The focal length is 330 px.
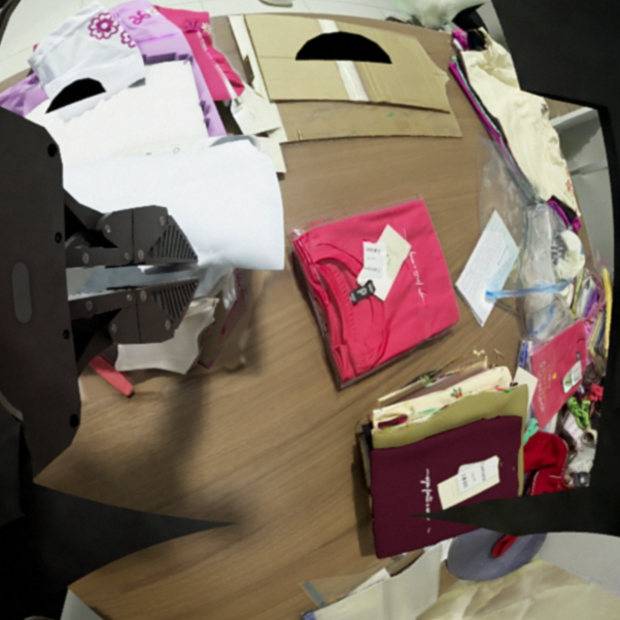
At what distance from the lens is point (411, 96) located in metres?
0.471

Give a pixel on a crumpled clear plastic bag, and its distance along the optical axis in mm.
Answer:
(505, 186), 529 mm

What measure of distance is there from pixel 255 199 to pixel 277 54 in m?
0.334

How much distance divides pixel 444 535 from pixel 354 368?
0.924 ft

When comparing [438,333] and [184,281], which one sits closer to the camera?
[184,281]

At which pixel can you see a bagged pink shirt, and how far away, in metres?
(391, 285), 0.421 metres

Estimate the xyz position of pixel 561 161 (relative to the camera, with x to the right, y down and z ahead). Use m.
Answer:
(0.677, -0.400, 0.631)

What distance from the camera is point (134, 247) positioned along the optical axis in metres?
0.123

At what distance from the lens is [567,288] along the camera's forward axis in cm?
55.1

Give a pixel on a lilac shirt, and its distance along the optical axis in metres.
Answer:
(140, 23), 0.243 metres

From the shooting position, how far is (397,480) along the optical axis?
1.142 feet

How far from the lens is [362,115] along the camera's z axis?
17.09 inches

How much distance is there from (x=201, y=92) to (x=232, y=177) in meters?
0.172

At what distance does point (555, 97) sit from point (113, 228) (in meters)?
0.132

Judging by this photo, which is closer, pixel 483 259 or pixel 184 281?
pixel 184 281

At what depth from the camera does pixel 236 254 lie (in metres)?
0.215

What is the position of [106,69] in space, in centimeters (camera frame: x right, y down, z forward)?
(-22.2, -26.6, 24.1)

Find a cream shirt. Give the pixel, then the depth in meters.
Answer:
(537, 132), 0.609 meters

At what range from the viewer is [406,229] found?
16.80 inches

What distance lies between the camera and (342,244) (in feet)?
1.275

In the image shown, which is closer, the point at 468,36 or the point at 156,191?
the point at 156,191
